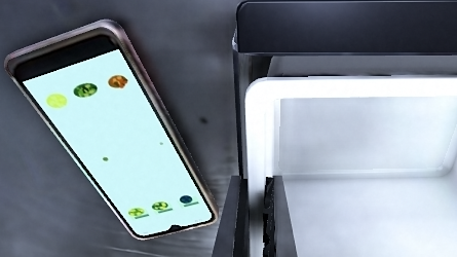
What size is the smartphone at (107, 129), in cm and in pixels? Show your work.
Actual span: about 16.3 cm
Opposite edges: (57, 36), (164, 235)
Apparent span = sqrt((164 - 57)^2 + (235 - 36)^2) = 226 px
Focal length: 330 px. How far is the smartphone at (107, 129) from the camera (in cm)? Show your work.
Distance = focal length * actual span / apparent span = 330 * 16.3 / 226 = 23.8 cm
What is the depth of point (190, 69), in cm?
20.6
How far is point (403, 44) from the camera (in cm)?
11.1
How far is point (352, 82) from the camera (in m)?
0.102
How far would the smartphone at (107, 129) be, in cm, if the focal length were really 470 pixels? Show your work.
Distance = focal length * actual span / apparent span = 470 * 16.3 / 226 = 33.9 cm
